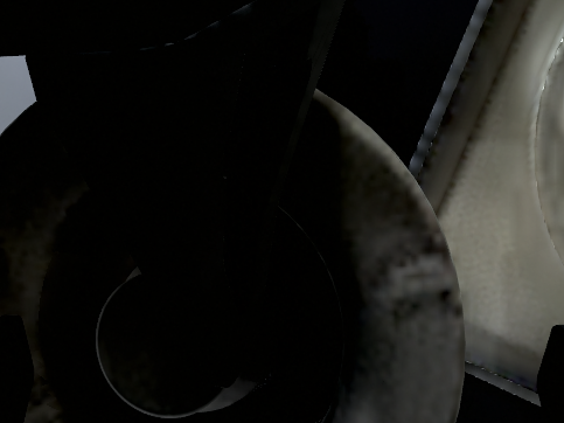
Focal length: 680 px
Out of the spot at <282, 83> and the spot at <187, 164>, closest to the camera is the spot at <187, 164>.
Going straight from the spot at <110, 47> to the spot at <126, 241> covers 0.035 metres.
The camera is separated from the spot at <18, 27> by 0.079 metres.
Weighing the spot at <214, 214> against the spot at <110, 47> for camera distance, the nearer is the spot at <110, 47>.
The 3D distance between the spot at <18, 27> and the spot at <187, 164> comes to 0.024 metres.
